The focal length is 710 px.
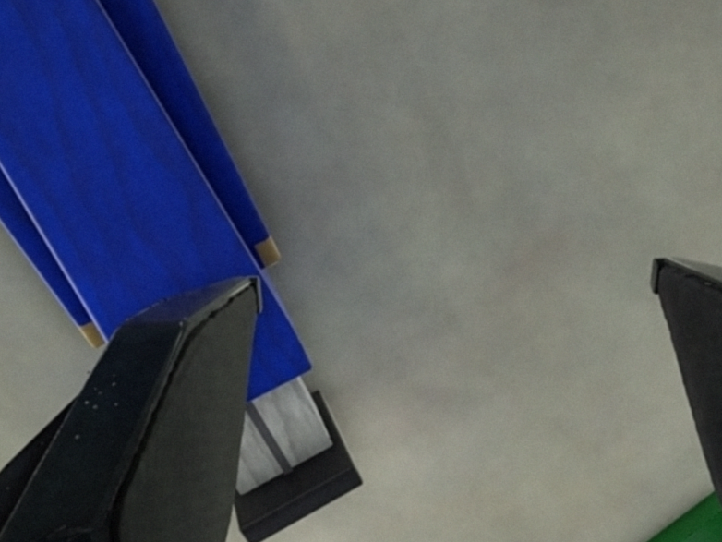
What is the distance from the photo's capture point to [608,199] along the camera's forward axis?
0.602ft

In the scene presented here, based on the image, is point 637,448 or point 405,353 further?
point 637,448

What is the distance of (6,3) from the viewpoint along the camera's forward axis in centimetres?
10.4

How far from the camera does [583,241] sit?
187 mm

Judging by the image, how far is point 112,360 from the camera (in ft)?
0.230

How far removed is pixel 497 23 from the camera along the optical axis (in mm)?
153

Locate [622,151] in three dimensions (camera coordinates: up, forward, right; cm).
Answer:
(3.1, 17.8, 6.8)

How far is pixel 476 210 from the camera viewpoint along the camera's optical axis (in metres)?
0.172

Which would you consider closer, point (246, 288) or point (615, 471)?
point (246, 288)

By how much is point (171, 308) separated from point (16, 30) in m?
0.053

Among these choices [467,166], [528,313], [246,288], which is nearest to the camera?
[246,288]

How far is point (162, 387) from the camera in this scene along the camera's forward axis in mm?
67

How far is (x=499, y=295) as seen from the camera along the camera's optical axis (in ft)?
0.609

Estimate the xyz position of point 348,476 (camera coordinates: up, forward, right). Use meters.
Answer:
(-0.044, 0.154, -0.002)

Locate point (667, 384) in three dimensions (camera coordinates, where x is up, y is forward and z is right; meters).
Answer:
(-0.037, 0.223, 0.100)

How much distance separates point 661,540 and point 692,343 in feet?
0.651

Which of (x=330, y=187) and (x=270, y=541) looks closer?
(x=330, y=187)

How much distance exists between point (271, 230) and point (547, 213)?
71mm

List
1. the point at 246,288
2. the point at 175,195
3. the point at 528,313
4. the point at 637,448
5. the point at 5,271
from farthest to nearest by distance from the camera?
the point at 637,448
the point at 528,313
the point at 5,271
the point at 175,195
the point at 246,288

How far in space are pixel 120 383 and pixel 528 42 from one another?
0.125m

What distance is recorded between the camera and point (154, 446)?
63 mm

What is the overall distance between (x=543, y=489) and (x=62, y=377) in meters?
0.146

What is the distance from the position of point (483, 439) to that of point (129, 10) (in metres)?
0.147
